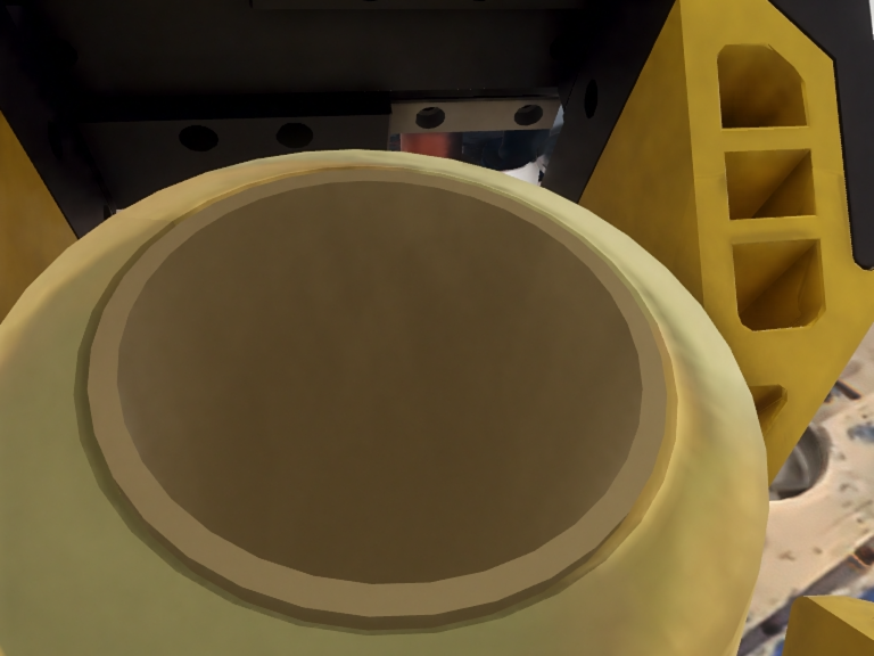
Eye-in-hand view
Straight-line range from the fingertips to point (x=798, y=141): 7.7 cm.
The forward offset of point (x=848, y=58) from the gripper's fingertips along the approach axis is 1.9 cm.
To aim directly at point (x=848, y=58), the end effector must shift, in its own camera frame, up.
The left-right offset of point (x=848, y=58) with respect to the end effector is 5.0 cm to the right.
